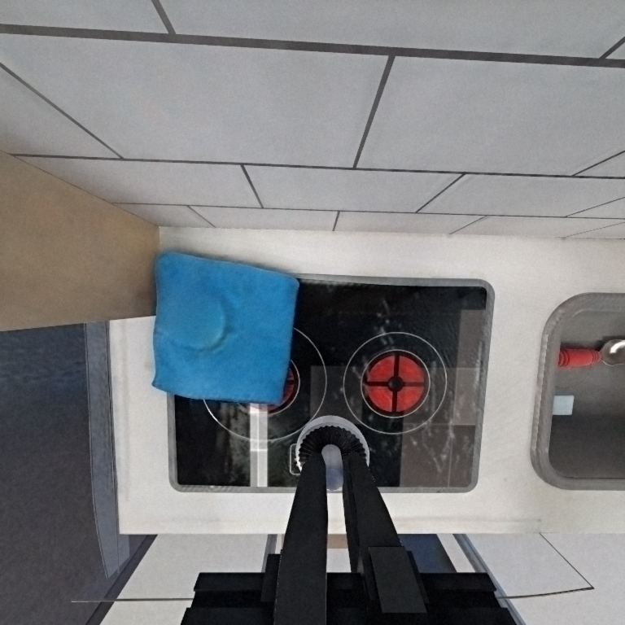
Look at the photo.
is the camera less than 8 inches away from the blue cloth @ (199,300)
Yes
What's the range from the camera to point (111,304), in inches? Leave out the unit.
4.5
Please tell me whether point (299,338) or point (328,459) is farther from the camera.
point (299,338)
